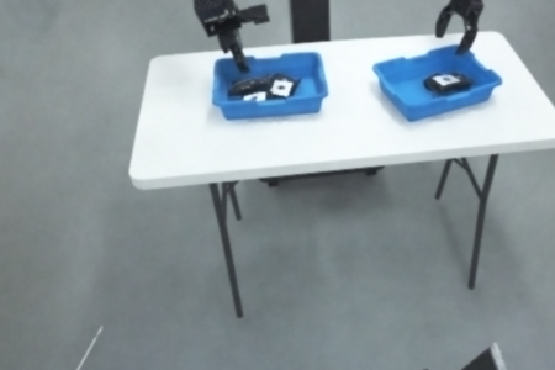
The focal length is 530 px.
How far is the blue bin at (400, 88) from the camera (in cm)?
161.0
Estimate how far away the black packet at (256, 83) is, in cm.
156.5
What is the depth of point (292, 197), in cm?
236.4
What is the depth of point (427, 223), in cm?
226.6
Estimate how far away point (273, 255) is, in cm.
213.5
